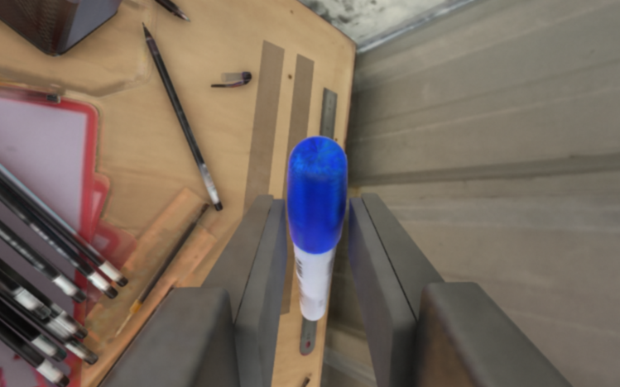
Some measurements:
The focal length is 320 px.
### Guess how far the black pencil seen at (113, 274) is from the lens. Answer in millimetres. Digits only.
245

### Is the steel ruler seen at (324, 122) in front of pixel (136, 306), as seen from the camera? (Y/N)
N

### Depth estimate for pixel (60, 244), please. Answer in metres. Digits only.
0.224

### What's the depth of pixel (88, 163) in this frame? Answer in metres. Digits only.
0.244

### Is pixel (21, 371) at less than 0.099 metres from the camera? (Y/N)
N

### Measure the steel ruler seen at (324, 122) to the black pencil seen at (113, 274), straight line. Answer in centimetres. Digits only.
27.8

